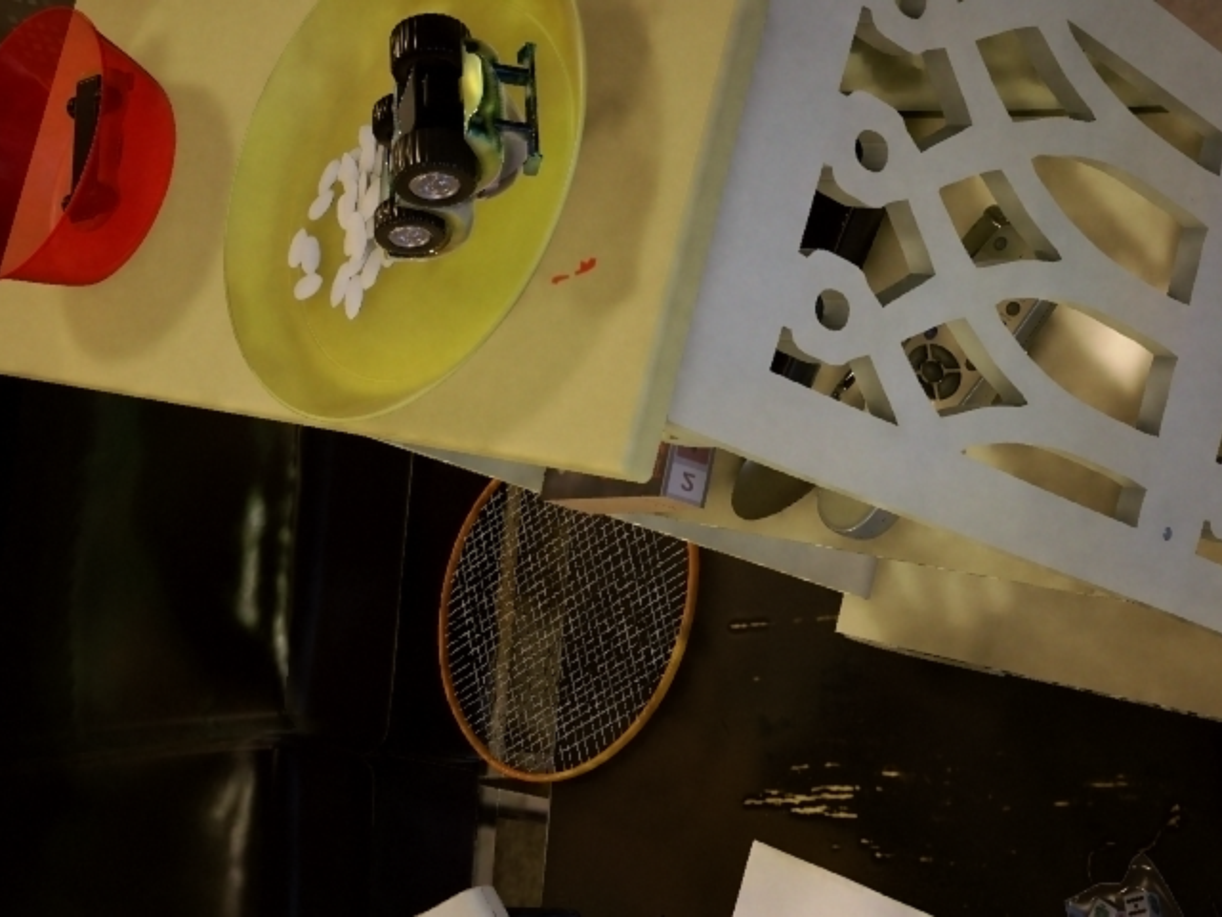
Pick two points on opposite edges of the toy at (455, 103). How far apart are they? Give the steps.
True size ≈ 7.7 cm
Edge pixels: (454, 19), (459, 248)
Apparent size = √((459 − 454)² + (248 − 19)²) = 229 px
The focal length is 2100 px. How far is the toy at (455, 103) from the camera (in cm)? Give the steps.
Distance from the camera = focal length × true size / apparent size = 2100 × 7.7 / 229 = 70.6 cm
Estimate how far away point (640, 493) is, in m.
1.051
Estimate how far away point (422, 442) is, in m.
0.727
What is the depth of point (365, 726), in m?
1.996
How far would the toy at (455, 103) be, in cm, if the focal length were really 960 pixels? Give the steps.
Distance from the camera = focal length × true size / apparent size = 960 × 7.7 / 229 = 32.3 cm
